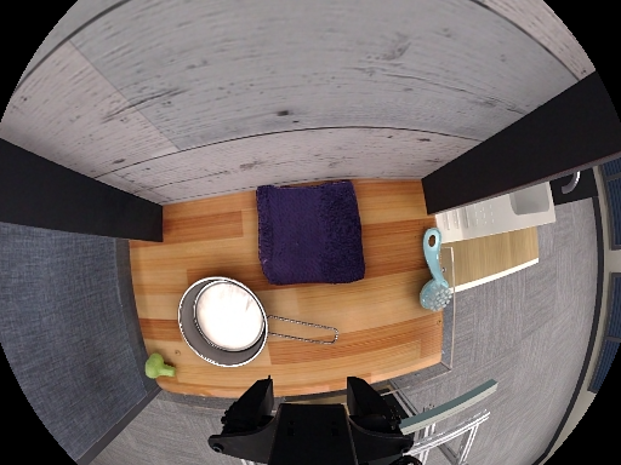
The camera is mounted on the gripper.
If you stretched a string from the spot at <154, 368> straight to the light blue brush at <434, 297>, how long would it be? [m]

0.344 metres

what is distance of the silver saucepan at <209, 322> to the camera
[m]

0.229 metres

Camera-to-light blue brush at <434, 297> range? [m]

0.219 metres

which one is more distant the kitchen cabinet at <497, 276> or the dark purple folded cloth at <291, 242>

the kitchen cabinet

